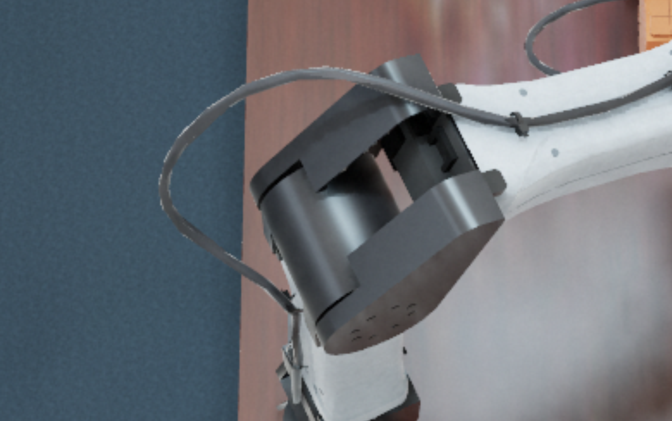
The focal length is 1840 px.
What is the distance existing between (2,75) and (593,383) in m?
0.68

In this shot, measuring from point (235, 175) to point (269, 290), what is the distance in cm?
68.3

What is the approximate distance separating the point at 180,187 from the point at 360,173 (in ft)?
2.47

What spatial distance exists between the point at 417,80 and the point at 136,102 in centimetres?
83.8

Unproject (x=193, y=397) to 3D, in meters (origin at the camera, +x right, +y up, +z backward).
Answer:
(-0.119, -0.157, -1.558)

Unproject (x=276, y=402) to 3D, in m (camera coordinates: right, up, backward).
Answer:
(-0.041, -0.132, -1.270)

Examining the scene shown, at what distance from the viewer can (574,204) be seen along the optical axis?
128.8cm

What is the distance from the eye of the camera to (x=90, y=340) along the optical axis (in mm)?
1585

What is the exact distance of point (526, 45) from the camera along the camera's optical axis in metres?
1.09

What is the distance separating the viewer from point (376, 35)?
134.7 centimetres

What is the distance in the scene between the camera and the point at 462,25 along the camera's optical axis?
4.401ft

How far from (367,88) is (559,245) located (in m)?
0.46

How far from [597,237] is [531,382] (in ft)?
0.37

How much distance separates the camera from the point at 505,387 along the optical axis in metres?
1.25

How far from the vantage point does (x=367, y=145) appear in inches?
33.28

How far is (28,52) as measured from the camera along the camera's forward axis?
1679mm

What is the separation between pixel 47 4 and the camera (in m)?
1.69

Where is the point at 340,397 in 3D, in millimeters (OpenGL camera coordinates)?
(3, -107, -1056)
